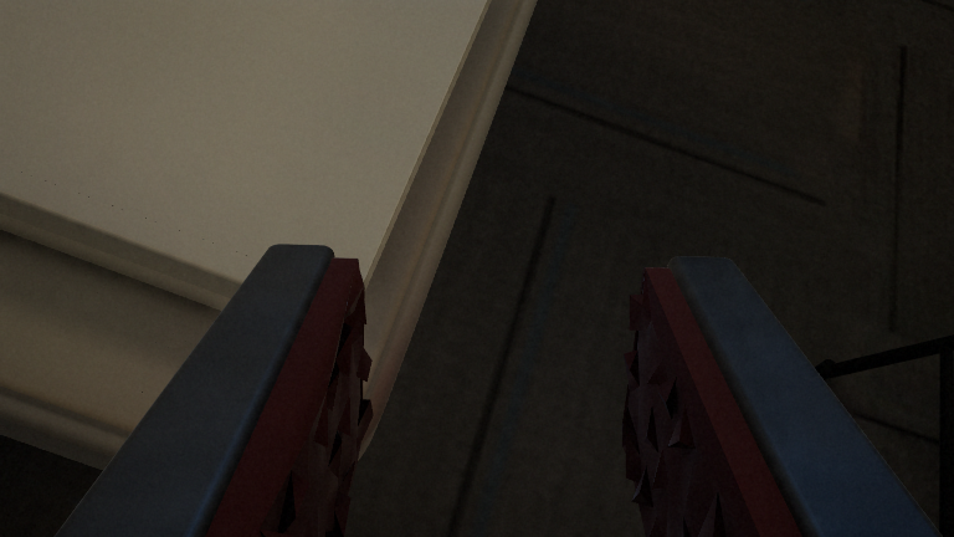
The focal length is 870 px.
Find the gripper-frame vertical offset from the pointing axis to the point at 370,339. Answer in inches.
down: 4.2
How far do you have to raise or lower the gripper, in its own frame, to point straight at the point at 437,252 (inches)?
down: 3.5
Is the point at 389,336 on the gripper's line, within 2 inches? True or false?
false
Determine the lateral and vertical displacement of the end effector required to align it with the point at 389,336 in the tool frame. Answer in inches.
left: 1.4; down: 4.2
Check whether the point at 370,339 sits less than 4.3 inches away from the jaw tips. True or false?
false
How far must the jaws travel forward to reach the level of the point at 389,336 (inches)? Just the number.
8.4
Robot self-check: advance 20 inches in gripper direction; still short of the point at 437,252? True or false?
false
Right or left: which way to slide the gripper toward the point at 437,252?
left
